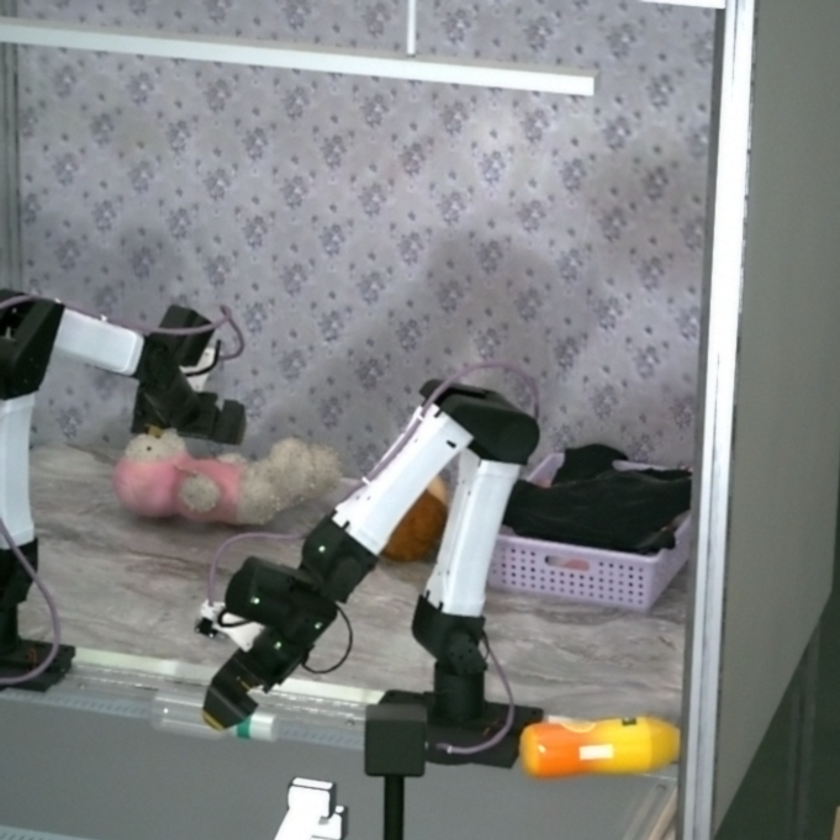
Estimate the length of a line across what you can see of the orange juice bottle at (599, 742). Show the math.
Real size ≈ 6.0 cm
Opposite edges: (598, 721), (601, 773)
Size in pixels = sqrt((601 - 598)^2 + (773 - 721)^2) = 52 px
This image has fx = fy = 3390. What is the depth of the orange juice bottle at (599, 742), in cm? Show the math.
Distance = focal length * real size / size in pixels = 3390 * 6.0 / 52 = 391.2 cm
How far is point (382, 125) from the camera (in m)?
4.74
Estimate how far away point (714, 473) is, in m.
3.67
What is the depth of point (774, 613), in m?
4.29
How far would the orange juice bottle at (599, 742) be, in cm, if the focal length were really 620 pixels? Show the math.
Distance = focal length * real size / size in pixels = 620 * 6.0 / 52 = 71.5 cm
